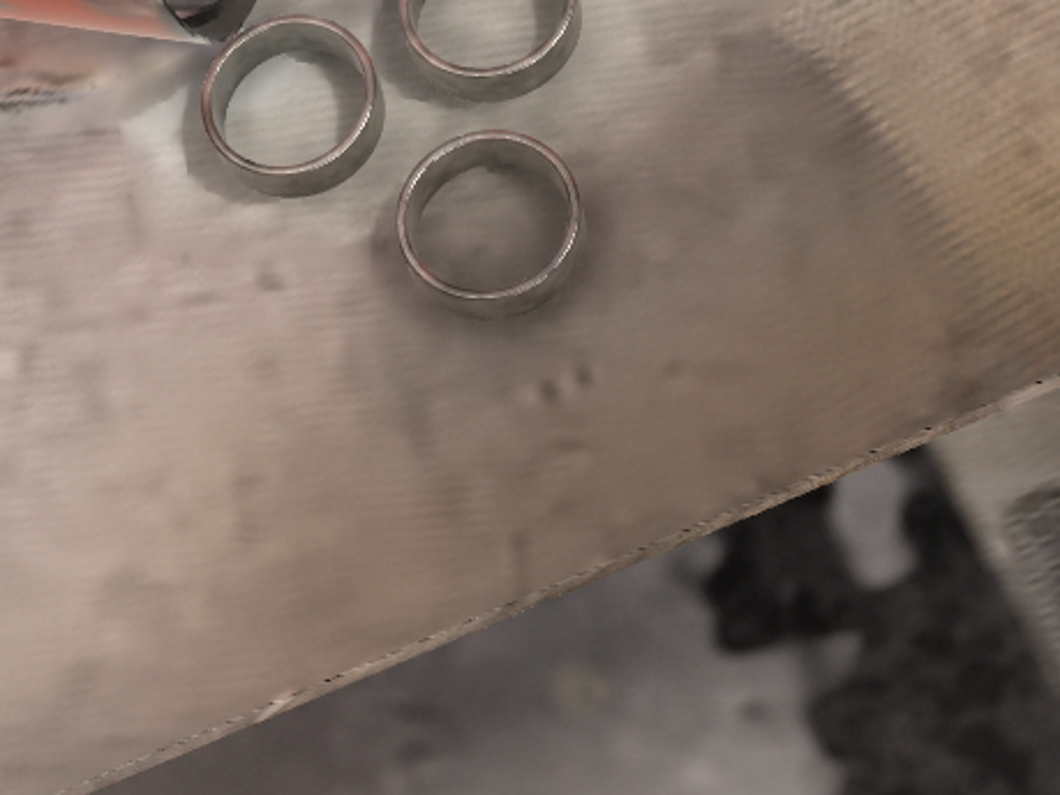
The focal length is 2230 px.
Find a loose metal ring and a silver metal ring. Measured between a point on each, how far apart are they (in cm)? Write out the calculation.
Loose metal ring: pixel (269, 183), depth ≈ 47.1 cm
Silver metal ring: pixel (467, 158), depth ≈ 46.5 cm
Difference in the image plane ≈ 4.2 cm
Depth difference = 47.1 - 46.5 = 0.6 cm
Straight-line distance = √(difference in the image plane² + depth difference²) = √(4.2² + 0.6²) = 4.2 cm
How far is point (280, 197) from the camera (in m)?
0.477
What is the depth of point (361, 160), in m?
0.473
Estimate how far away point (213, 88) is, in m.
0.476
